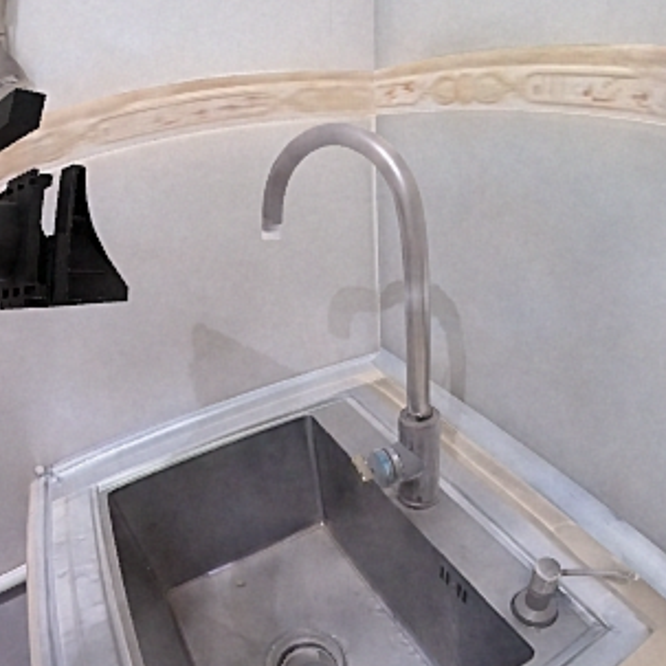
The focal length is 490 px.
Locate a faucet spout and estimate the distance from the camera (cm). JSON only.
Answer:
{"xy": [372, 146], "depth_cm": 40.0}

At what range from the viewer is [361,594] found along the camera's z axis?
62.1cm

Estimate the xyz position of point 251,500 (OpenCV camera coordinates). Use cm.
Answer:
(-12.6, 24.1, 69.0)

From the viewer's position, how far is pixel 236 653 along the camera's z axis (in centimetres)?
55.1

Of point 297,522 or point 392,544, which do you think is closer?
point 392,544

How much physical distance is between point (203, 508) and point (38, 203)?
49.7cm

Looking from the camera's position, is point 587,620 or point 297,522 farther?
point 297,522

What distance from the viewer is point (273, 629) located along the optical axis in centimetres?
58.5

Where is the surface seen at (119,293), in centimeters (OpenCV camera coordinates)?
(-17.4, -4.1, 38.0)

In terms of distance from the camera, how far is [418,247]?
1.327 ft

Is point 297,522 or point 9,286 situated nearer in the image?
point 9,286

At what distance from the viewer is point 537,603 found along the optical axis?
0.334 m

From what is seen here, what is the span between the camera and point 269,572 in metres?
0.679

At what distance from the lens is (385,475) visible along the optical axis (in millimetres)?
457

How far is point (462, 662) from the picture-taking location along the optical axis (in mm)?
434

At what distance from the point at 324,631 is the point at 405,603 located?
13.1 centimetres

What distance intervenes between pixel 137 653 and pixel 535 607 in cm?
36.7

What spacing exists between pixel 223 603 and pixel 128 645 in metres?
0.295
